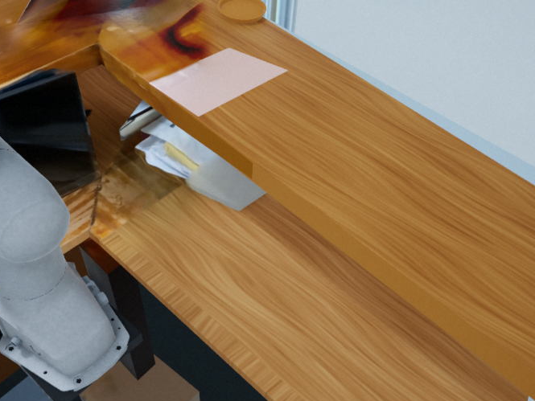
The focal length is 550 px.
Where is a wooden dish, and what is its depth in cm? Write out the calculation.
Location: (255, 9)
Edges: (218, 8), (266, 8)
Size in the image = 266 - 218 = 48 px
True size ≈ 11.0 cm
Distance = focal length * true size / size in the image = 550 * 11.0 / 48 = 126.0 cm
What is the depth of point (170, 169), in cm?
123.0
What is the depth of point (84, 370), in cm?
90.1
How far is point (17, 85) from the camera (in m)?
1.057
